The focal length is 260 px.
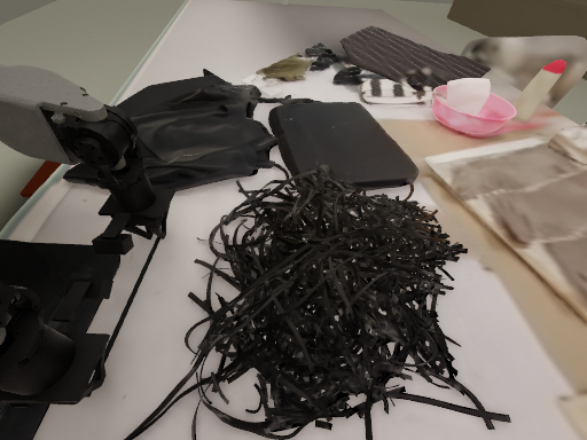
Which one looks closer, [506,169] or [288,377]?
[288,377]

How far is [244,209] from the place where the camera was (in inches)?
22.36

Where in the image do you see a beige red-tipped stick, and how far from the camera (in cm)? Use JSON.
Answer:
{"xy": [526, 108], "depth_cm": 95.5}

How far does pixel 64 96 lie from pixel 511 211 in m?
0.890

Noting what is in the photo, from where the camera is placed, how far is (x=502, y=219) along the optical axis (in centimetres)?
61.2

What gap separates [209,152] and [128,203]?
0.294 meters

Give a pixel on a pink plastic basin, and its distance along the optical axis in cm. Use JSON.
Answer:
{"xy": [500, 111], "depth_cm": 94.8}

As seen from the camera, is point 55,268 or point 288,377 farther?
point 55,268

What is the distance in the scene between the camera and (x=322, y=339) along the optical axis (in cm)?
38.0

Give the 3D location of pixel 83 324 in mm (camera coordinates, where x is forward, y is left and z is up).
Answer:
(399, 328, -164)

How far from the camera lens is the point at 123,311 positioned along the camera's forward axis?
0.417 meters

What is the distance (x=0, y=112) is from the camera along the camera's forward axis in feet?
1.012

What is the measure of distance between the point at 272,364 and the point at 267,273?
0.132m

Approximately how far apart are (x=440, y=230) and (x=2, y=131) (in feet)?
2.507

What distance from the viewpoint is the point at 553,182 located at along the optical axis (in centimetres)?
72.5

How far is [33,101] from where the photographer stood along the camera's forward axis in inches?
11.75

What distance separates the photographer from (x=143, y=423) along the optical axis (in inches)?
12.68

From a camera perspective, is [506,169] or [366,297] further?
[506,169]

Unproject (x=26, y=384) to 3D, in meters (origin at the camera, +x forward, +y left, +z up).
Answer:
(0.241, 0.251, -0.155)
